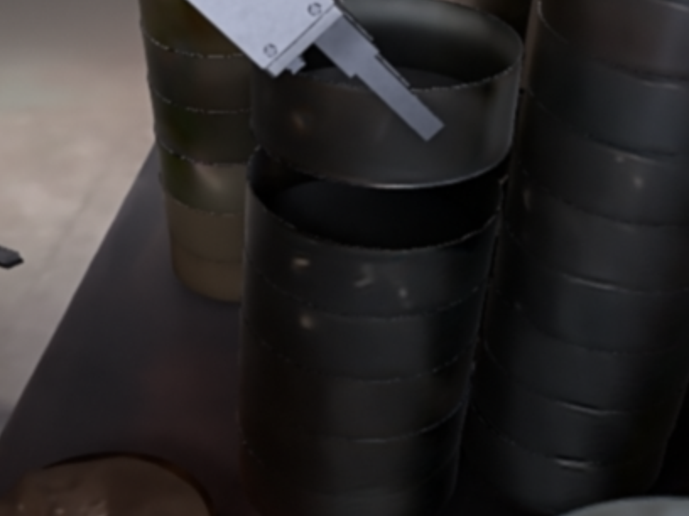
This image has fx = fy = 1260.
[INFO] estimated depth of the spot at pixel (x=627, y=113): 28in
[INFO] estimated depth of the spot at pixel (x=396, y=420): 32in
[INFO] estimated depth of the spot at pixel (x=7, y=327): 91in
